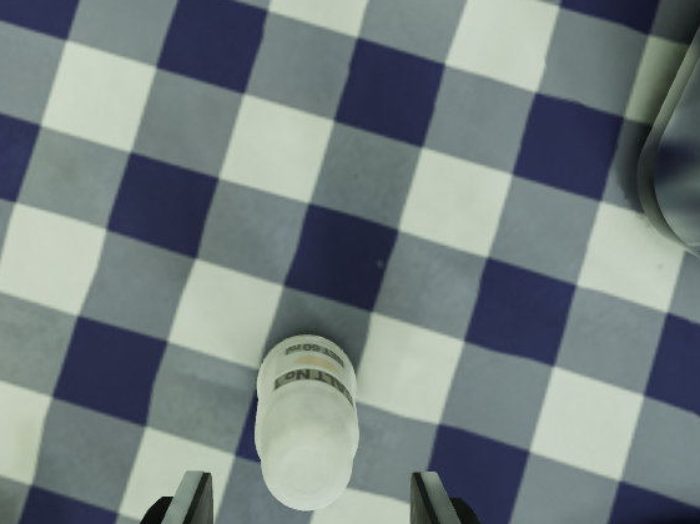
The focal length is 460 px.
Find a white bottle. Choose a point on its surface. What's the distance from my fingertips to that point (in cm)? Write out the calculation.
Where the fingertips would meet: pixel (310, 494), depth: about 13.0 cm
White bottle: pixel (310, 421), depth: about 14.2 cm
Forward = object depth - fingertip depth = 14.2 - 13.0 = 1.2 cm
Right of the fingertips: about 0.0 cm
Down from the fingertips: about -1.5 cm
Straight-line distance = sqrt(forward^2 + right^2 + down^2) = sqrt(1.2^2 + 0.0^2 + (-1.5)^2) = 1.9 cm
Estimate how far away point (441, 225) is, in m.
0.212
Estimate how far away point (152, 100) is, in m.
0.213
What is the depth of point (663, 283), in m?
0.212
